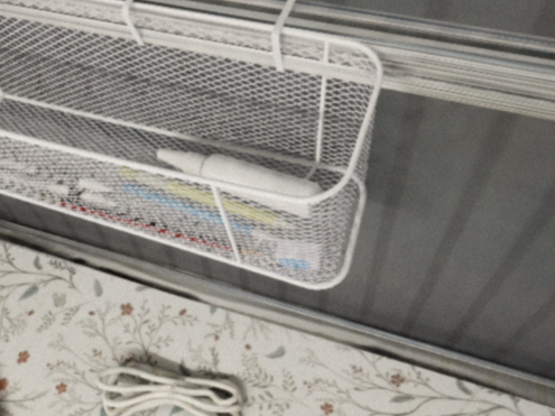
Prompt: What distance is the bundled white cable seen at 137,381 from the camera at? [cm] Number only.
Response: 62.6

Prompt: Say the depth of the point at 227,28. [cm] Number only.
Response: 30.3

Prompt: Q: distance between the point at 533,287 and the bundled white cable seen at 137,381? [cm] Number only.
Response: 46.1

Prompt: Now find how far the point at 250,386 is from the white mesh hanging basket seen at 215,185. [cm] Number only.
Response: 45.1

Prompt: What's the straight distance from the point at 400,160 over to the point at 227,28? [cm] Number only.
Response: 17.1

